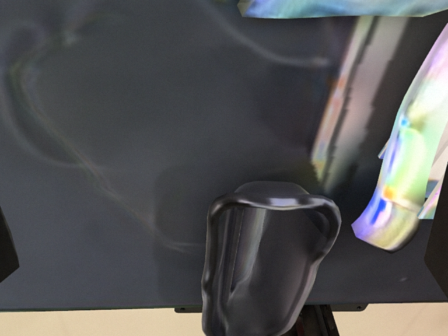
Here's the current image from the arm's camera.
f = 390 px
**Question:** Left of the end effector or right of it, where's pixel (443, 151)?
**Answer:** It's right for pixel (443, 151).

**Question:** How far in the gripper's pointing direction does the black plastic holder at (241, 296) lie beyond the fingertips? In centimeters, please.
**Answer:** 11.3cm ahead.

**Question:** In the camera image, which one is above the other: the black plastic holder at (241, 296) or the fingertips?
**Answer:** In the camera image, the fingertips are above the black plastic holder at (241, 296).

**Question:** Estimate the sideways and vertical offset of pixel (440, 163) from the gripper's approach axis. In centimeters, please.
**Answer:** Go 8.4cm right and 3.3cm down.

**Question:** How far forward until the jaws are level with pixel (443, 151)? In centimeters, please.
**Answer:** About 8.5cm, forward only.

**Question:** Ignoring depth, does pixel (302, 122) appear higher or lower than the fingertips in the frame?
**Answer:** Pixel (302, 122) is higher in the frame.

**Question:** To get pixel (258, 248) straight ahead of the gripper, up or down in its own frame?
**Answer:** You'd move down.

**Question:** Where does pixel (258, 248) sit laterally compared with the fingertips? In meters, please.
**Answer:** Should be 0.015m right.

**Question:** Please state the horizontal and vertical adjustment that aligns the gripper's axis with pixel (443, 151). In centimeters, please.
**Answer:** The gripper should go 8.2cm right and 2.7cm down.

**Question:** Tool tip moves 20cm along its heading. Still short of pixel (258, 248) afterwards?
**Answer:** No.

